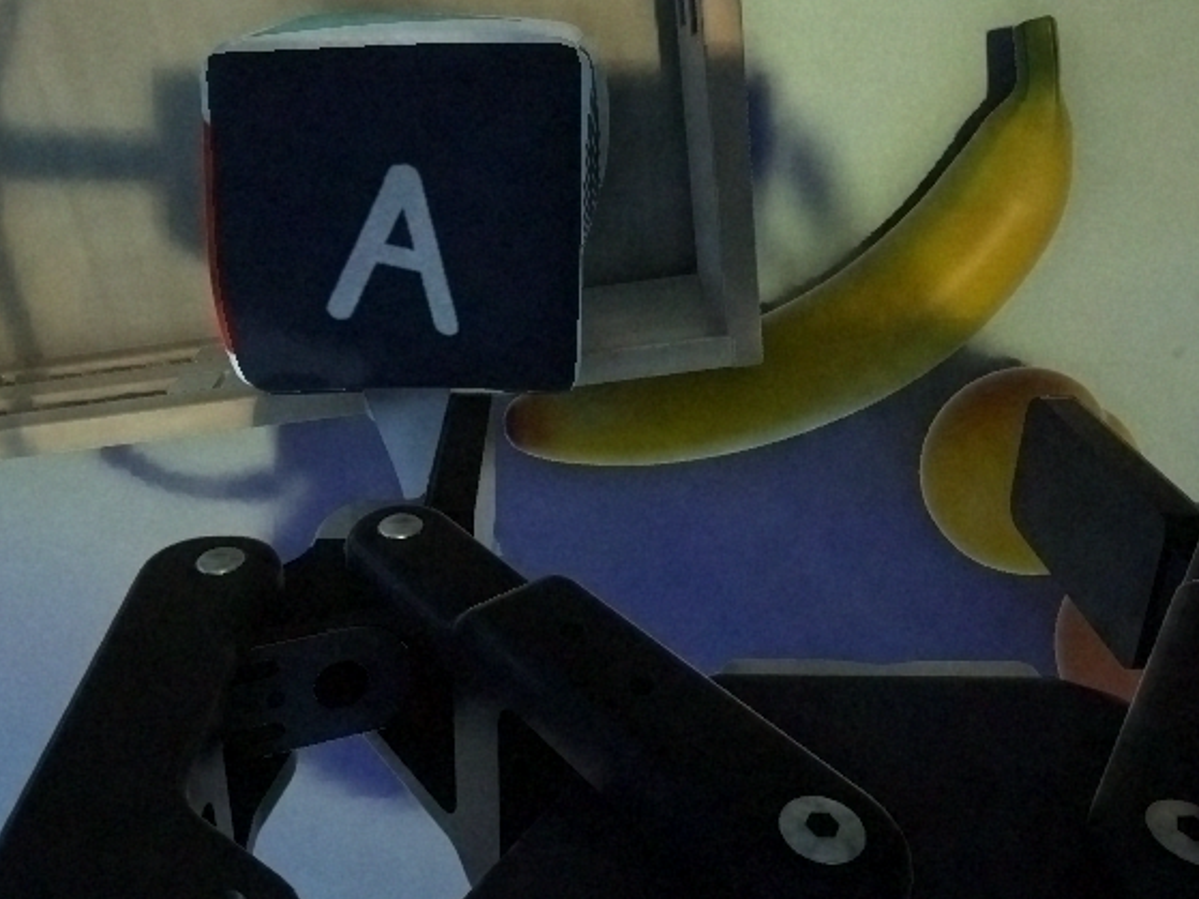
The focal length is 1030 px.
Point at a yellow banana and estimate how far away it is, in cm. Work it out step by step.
Location: (882, 335)
Edge pixels: (613, 465), (1072, 124)
Size in the image = sqrt((1072 - 613)^2 + (465 - 124)^2) = 572 px
Physical size ≈ 15.0 cm
Depth = focal length * physical size / size in the image = 1030 * 15.0 / 572 = 27.0 cm
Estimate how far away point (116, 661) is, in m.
0.09
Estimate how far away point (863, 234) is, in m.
0.30
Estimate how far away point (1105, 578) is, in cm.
13.4
